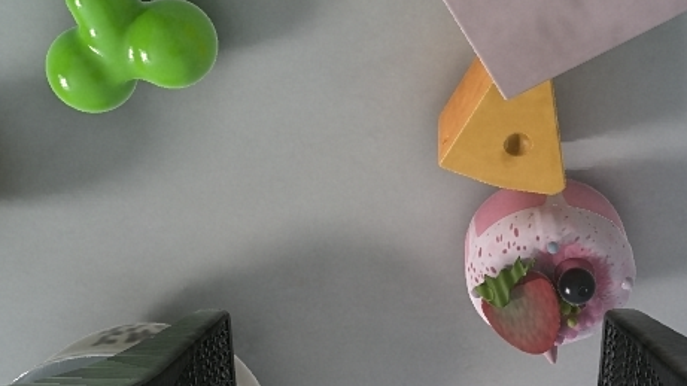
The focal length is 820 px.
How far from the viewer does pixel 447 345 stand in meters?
0.390

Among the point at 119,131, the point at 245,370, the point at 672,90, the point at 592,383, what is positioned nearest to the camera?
the point at 672,90

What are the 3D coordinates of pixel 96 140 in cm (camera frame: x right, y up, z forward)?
(-9.8, 2.1, 33.8)

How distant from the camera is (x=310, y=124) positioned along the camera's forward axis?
0.323m

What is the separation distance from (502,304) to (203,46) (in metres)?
0.141

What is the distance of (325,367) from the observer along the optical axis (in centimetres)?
40.7

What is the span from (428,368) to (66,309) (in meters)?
0.175

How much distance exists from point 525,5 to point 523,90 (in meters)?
0.019

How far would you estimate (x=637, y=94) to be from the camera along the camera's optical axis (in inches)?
11.88

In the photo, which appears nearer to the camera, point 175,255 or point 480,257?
point 480,257

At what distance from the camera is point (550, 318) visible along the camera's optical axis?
30.6 cm

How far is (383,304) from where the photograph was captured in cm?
37.8

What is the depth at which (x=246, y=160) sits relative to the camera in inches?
13.25

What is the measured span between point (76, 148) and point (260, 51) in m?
0.090

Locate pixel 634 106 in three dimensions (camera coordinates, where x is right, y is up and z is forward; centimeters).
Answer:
(11.0, 3.3, 30.5)

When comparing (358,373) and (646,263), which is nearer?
(646,263)

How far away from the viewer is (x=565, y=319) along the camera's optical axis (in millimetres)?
313
